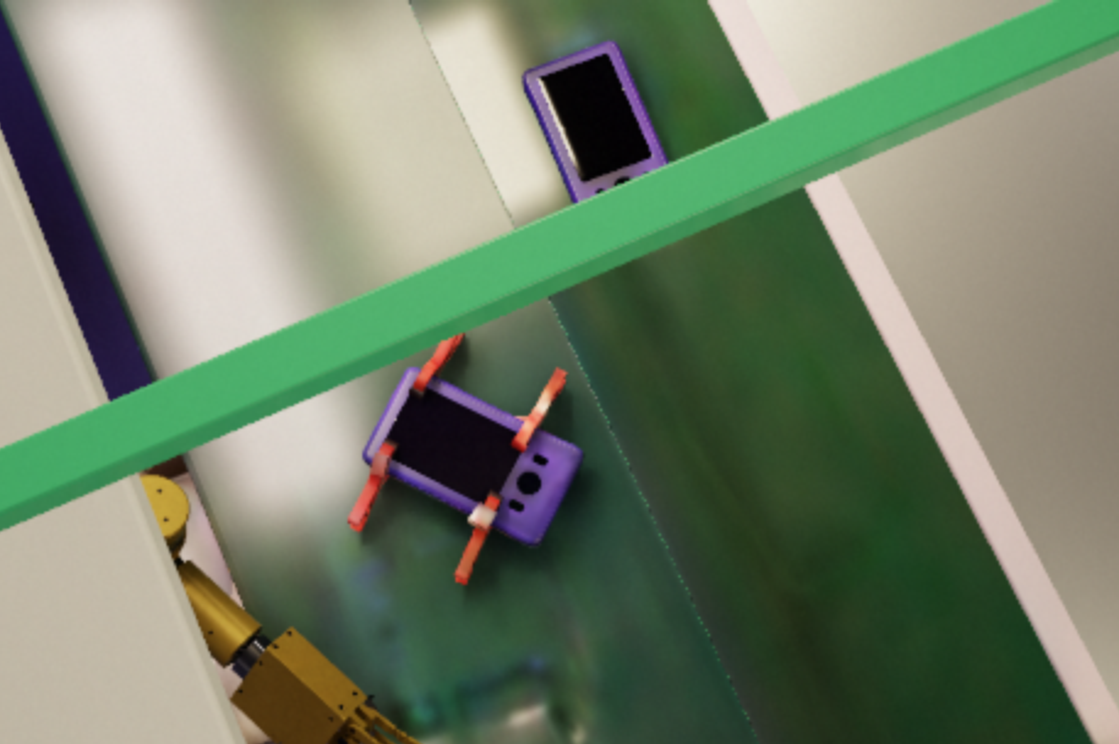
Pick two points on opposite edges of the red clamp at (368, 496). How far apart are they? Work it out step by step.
Real size ≈ 9.5 cm
Opposite edges: (355, 528), (391, 440)
Apparent size = √((391 - 355)² + (528 - 440)²) = 95 px
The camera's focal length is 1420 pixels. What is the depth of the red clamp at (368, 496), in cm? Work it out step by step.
Distance = focal length × real size / apparent size = 1420 × 9.5 / 95 = 142.0 cm
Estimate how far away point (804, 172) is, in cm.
54.5
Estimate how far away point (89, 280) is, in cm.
219.5
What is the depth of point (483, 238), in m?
1.50
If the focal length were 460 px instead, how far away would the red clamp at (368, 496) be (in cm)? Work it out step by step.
Distance = focal length × real size / apparent size = 460 × 9.5 / 95 = 46.0 cm
